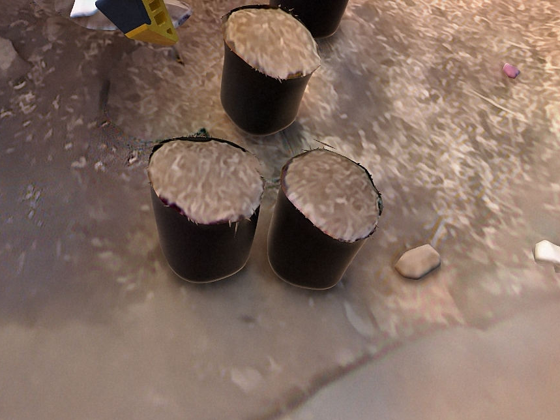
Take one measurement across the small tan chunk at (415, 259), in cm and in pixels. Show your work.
Physical size ≈ 3.0 cm
Endpoints: (409, 250), (425, 275)
Size in pixels = sqrt((425 - 409)^2 + (275 - 250)^2) = 30 px
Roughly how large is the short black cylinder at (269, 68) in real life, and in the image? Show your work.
Physical size ≈ 13.1 cm
Endpoints: (269, 4), (270, 134)
Size in pixels = sqrt((270 - 269)^2 + (134 - 4)^2) = 130 px
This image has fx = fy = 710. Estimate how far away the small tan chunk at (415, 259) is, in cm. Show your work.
Depth = focal length * physical size / size in pixels = 710 * 3.0 / 30 = 71.0 cm
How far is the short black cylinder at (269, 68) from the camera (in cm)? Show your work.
Depth = focal length * physical size / size in pixels = 710 * 13.1 / 130 = 71.5 cm
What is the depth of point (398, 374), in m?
0.633
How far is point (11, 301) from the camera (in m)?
0.645
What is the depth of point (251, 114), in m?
0.731
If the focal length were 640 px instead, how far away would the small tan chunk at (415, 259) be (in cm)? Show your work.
Depth = focal length * physical size / size in pixels = 640 * 3.0 / 30 = 64.0 cm
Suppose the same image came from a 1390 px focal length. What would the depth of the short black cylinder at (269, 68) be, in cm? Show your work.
Depth = focal length * physical size / size in pixels = 1390 * 13.1 / 130 = 140.1 cm
